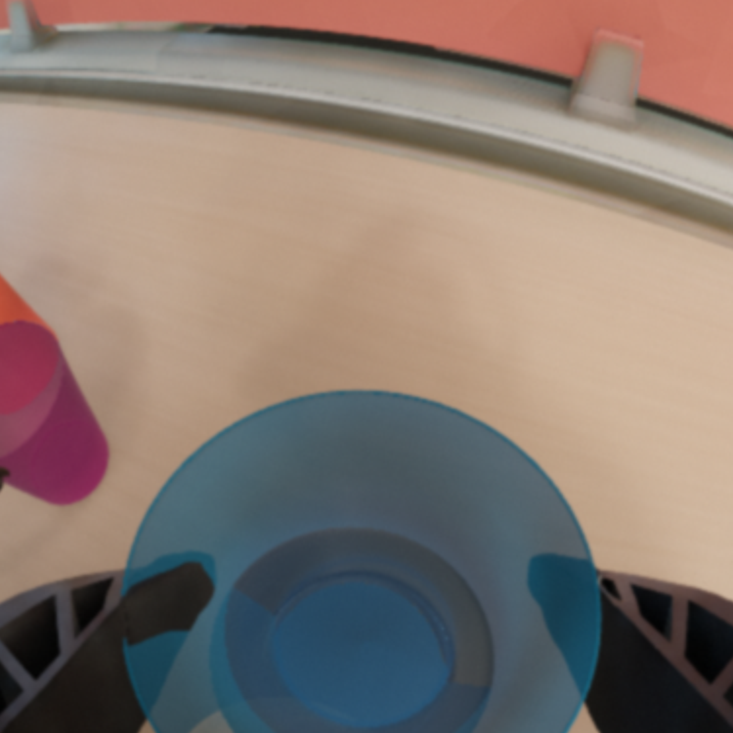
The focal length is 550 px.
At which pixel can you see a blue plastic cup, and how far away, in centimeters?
(444, 552), 14.0 centimeters

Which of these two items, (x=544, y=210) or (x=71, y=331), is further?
(x=544, y=210)

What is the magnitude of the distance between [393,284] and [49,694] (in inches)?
12.69

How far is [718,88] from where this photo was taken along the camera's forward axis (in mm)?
337

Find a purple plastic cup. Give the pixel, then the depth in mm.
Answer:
(28, 409), 274 mm

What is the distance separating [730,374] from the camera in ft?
1.02

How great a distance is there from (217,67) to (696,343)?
1.589ft

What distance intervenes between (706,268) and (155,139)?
1.630 feet

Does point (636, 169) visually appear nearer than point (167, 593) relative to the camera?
No

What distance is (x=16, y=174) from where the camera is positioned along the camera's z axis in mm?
440

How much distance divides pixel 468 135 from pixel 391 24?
12.0 cm

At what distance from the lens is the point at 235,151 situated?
441mm

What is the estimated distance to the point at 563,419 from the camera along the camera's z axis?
298mm

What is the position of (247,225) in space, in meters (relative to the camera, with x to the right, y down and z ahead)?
(-0.089, -0.103, 0.387)

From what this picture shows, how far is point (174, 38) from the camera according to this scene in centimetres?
48.7

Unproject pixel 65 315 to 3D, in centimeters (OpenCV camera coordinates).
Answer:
(-21.1, -3.2, 34.2)

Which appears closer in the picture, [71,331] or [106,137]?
[71,331]

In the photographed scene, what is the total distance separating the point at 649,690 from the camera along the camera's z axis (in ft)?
0.20

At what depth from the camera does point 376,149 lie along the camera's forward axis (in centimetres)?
47.4
